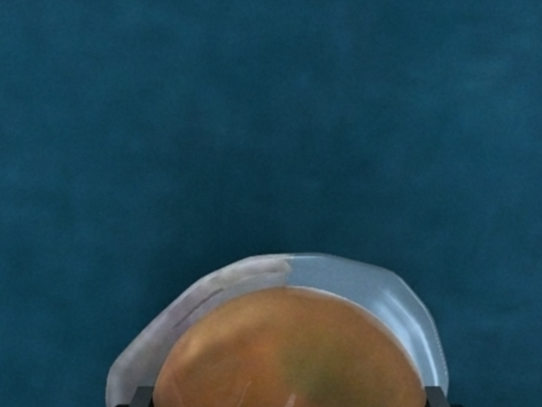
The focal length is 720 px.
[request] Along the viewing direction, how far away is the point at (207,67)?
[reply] 231 mm.
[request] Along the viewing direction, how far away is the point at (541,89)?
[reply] 230 mm.
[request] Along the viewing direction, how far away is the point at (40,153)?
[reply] 237 mm.
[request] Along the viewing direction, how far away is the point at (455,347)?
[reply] 248 mm.
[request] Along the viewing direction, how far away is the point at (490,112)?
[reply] 232 mm.
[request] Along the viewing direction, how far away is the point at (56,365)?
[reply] 252 mm.
